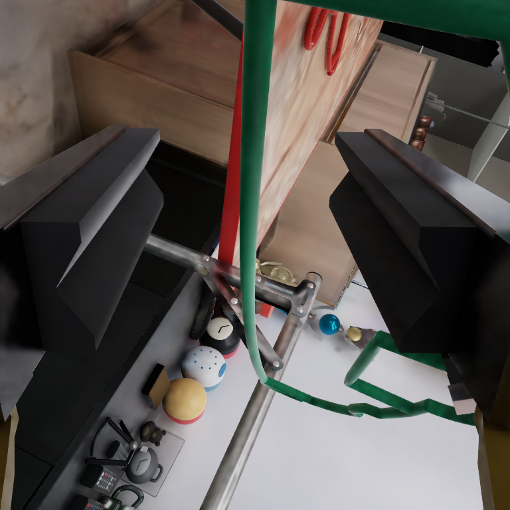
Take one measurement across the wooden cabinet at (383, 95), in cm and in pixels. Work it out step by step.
Physical size ≈ 14.9 cm
Opposite edges: (361, 87), (413, 106)
Apparent size = sqrt((413 - 361)^2 + (106 - 87)^2) = 55 px
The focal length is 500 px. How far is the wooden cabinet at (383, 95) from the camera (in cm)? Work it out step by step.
Distance from the camera = focal length * physical size / apparent size = 500 * 14.9 / 55 = 135.5 cm
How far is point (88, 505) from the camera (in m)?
0.942
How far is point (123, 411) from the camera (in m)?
1.019
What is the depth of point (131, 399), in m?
1.043
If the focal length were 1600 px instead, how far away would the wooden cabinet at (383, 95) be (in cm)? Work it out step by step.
Distance from the camera = focal length * physical size / apparent size = 1600 * 14.9 / 55 = 433.5 cm
